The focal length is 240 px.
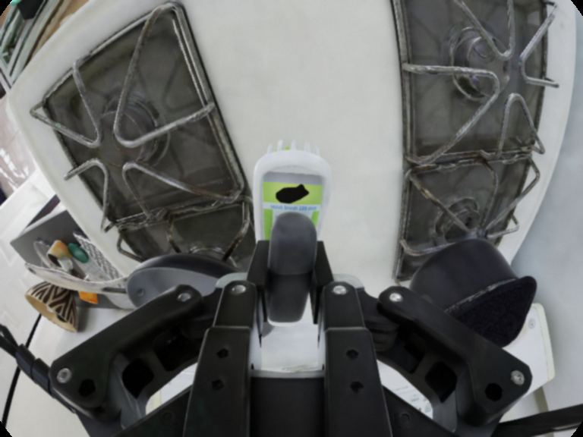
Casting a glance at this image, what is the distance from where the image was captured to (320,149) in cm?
23.6

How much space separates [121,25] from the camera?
0.447ft

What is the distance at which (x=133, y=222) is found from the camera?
0.950ft

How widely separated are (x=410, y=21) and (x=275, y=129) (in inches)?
6.90

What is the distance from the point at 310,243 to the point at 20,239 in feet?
4.070

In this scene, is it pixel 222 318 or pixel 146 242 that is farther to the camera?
pixel 146 242

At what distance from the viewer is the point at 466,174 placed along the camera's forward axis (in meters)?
0.267

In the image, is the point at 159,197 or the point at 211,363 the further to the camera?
the point at 159,197

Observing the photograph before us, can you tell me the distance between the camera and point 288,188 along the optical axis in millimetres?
116

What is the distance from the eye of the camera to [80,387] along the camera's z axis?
33mm

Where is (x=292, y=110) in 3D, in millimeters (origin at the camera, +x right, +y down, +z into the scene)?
(1, -99, 209)

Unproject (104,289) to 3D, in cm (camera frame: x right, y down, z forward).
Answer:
(-24.9, 9.4, 24.9)

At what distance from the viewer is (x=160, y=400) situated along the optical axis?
329mm

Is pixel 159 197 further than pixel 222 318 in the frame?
Yes

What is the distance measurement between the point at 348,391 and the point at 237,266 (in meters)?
0.354

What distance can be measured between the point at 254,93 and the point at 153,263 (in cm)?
19.8

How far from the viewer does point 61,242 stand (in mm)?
557
